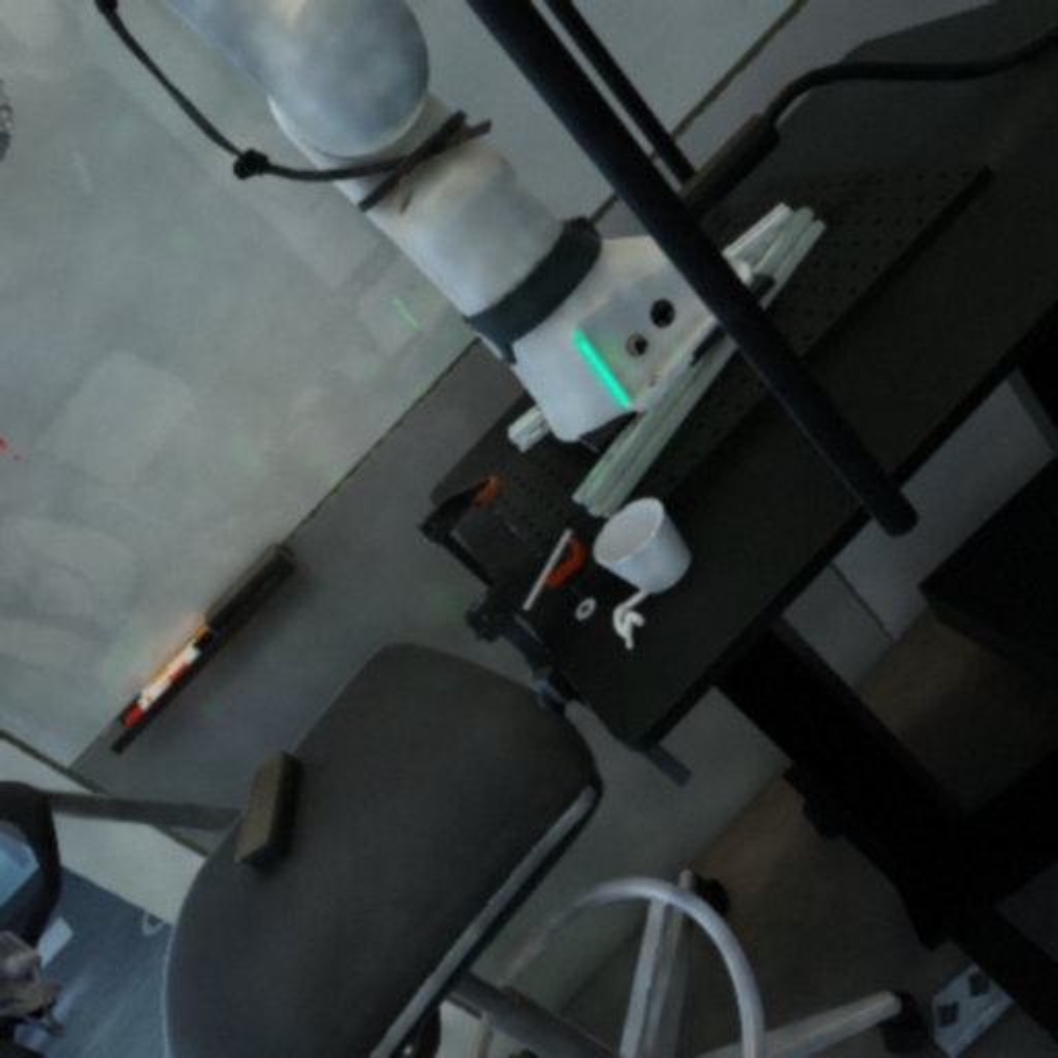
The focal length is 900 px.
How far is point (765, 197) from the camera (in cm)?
94.0
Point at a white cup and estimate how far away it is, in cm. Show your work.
Pixel: (620, 550)
Opposite edges: (616, 512), (665, 590)
Span in the image = √((665 − 616)² + (590 − 512)²) = 92 px
Real span ≈ 6.7 cm
Depth = focal length × real span ÷ span in the image = 900 × 6.7 ÷ 92 = 65.5 cm
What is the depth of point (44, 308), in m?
1.000
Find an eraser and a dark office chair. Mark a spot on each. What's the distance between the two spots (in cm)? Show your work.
Eraser: pixel (269, 784), depth ≈ 101.0 cm
Dark office chair: pixel (463, 780), depth ≈ 83.0 cm
Gap across the image ≈ 23.7 cm
Depth gap = 101.0 − 83.0 = 18.0 cm
Straight-line distance = √(gap across the image² + depth gap²) = √(23.7² + 18.0²) = 29.8 cm
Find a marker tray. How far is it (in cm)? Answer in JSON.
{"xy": [209, 647], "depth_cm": 108.6}
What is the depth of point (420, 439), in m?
1.187
